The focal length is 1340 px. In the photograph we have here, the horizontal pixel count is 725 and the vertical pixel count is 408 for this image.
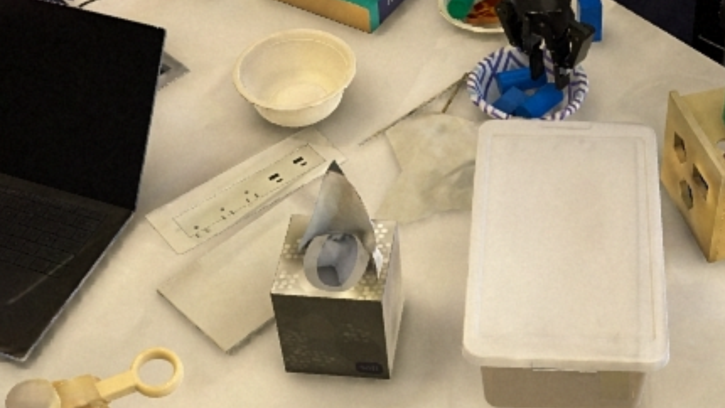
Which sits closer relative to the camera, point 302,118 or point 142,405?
point 142,405

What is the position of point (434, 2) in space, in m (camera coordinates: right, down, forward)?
(0.099, -0.279, 1.839)

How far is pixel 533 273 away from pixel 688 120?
0.878ft

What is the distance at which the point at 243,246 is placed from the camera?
154.4 centimetres

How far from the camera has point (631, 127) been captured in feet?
4.776

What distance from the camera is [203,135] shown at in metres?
1.689

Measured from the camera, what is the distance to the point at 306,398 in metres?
1.401

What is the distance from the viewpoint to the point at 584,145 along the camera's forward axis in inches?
56.91

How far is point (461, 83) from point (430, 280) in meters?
0.327

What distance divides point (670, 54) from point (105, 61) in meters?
0.717

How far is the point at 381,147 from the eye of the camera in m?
1.649

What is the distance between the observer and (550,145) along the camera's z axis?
1.450m

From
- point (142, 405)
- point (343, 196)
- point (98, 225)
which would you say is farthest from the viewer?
point (98, 225)

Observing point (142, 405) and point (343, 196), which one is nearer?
point (343, 196)

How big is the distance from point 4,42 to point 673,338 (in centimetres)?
85.8

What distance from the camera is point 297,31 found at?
1.722 metres

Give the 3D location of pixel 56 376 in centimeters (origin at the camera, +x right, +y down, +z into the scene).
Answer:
(-32.2, 18.2, 144.9)
